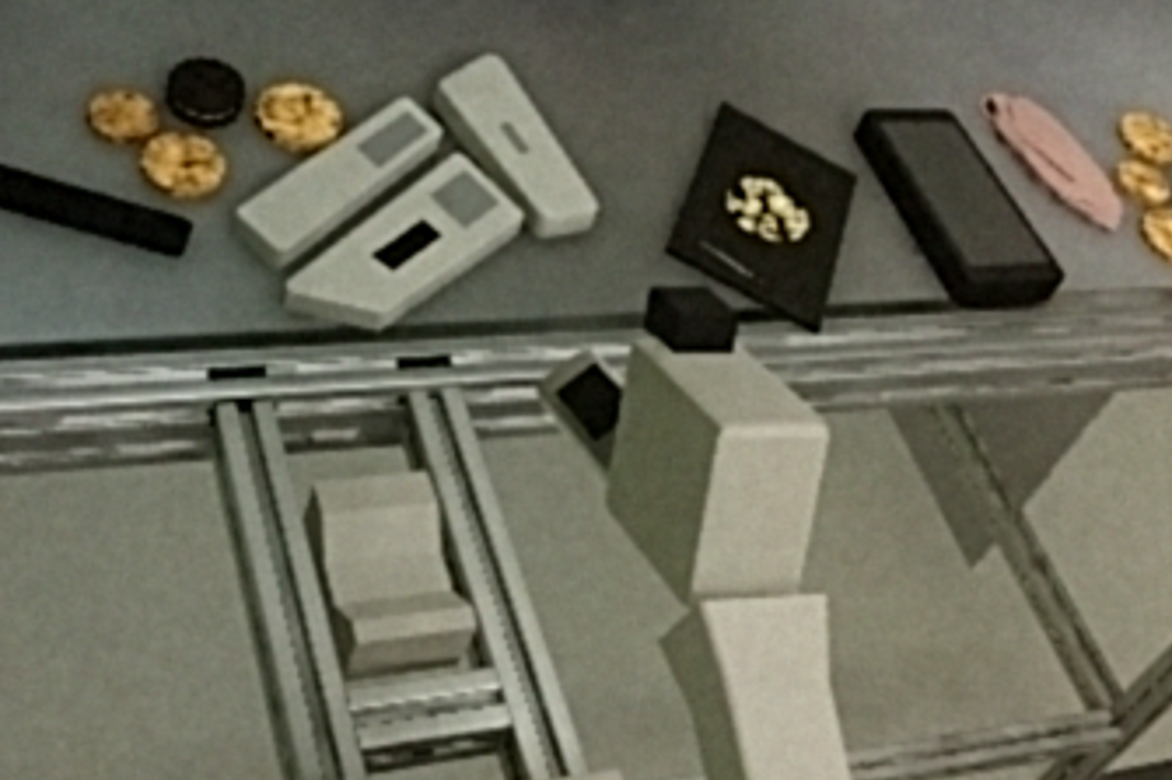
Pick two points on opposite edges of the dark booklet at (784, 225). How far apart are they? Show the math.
Physical size ≈ 10.1 cm
Opposite edges: (693, 176), (839, 256)
Apparent size = √((839 - 693)² + (256 - 176)²) = 166 px
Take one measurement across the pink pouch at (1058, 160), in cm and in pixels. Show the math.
Physical size ≈ 12.8 cm
Opposite edges: (992, 94), (1119, 221)
Apparent size = √((1119 - 992)² + (221 - 94)²) = 180 px
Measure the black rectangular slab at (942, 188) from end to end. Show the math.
Physical size ≈ 16.0 cm
Opposite edges: (889, 108), (1019, 304)
Apparent size = √((1019 - 889)² + (304 - 108)²) = 235 px
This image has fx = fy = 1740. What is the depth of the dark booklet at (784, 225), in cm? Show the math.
Distance from the camera = focal length × physical size / apparent size = 1740 × 10.1 / 166 = 105.9 cm
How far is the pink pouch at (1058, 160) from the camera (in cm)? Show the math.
Distance from the camera = focal length × physical size / apparent size = 1740 × 12.8 / 180 = 123.7 cm
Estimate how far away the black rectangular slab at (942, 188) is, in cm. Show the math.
Distance from the camera = focal length × physical size / apparent size = 1740 × 16.0 / 235 = 118.5 cm
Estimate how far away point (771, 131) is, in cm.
113.3
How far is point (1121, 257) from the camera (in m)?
1.152
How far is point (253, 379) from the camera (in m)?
0.885
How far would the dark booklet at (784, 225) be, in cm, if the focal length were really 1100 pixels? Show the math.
Distance from the camera = focal length × physical size / apparent size = 1100 × 10.1 / 166 = 66.9 cm
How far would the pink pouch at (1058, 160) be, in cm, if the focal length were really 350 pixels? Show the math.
Distance from the camera = focal length × physical size / apparent size = 350 × 12.8 / 180 = 24.9 cm
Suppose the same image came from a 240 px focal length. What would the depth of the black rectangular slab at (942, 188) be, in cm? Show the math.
Distance from the camera = focal length × physical size / apparent size = 240 × 16.0 / 235 = 16.3 cm
